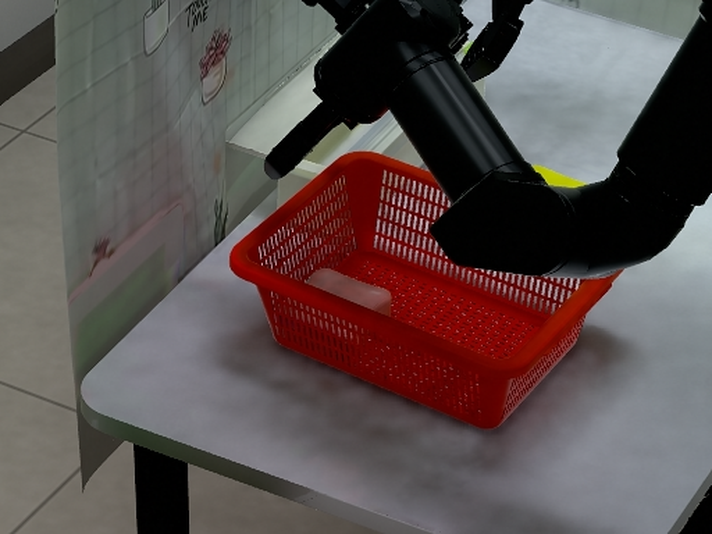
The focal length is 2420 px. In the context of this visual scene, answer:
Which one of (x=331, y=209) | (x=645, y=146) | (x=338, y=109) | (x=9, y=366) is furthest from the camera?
(x=9, y=366)

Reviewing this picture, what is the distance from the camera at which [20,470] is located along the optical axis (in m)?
3.399

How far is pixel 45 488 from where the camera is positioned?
11.049 ft

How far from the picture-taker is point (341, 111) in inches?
85.64

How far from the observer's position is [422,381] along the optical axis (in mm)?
2348

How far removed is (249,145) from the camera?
2577 millimetres

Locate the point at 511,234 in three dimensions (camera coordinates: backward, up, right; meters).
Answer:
(-2.012, 0.027, 0.129)

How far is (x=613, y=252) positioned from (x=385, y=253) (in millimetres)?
536

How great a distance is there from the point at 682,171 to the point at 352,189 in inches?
23.25

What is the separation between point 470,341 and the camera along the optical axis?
2403 mm

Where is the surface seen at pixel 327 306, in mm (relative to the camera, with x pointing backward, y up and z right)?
(-2280, -37, -27)

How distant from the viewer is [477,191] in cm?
203.5

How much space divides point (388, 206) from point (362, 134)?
0.484 feet

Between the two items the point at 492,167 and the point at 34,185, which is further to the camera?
the point at 34,185

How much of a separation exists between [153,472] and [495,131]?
0.539 m

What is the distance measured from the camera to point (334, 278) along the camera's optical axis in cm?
242.8

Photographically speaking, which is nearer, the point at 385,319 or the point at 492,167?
the point at 492,167
